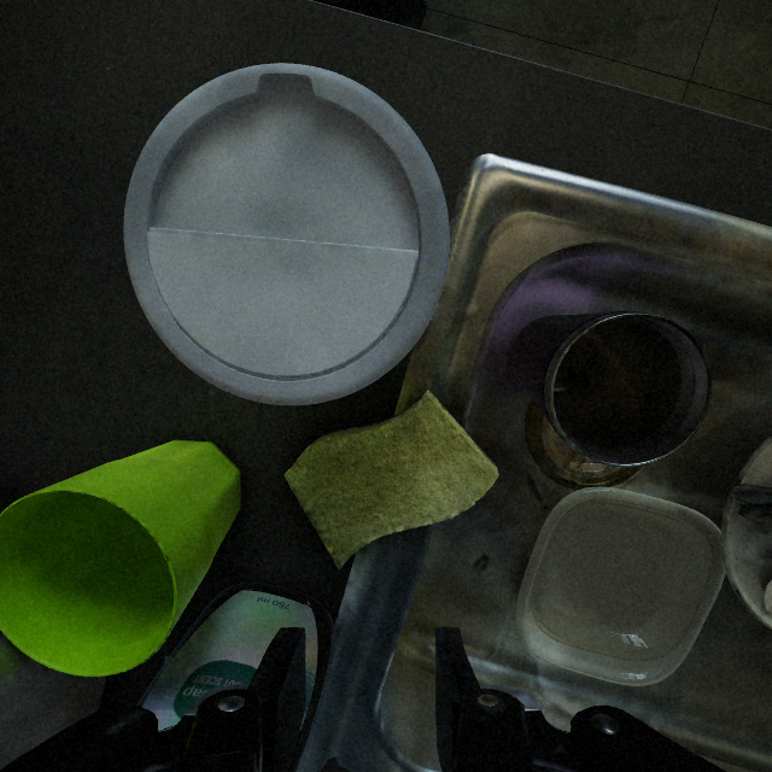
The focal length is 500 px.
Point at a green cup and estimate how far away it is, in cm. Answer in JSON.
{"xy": [150, 545], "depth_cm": 30.0}
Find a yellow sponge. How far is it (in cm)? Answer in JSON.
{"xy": [402, 493], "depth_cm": 29.2}
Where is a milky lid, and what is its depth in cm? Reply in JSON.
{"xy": [626, 626], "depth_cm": 43.2}
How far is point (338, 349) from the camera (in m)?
0.119
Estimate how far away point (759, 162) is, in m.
0.267
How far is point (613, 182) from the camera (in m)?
0.274
